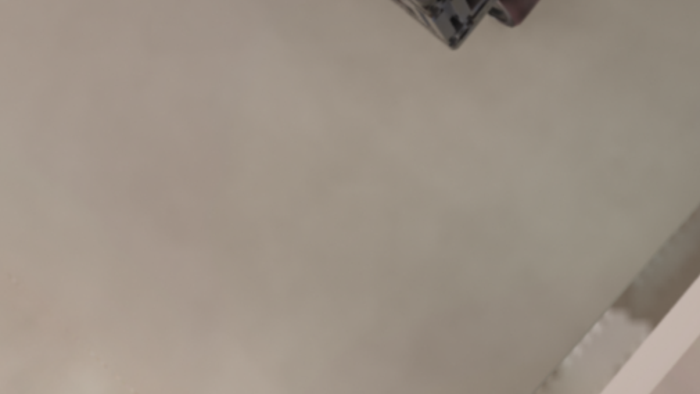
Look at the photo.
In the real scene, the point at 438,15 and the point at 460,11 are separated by 0.04m, point to point.
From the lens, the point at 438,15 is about 0.56m away.
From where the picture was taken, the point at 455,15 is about 0.61m away.
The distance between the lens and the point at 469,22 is 0.63m.
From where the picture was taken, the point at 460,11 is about 0.59m away.
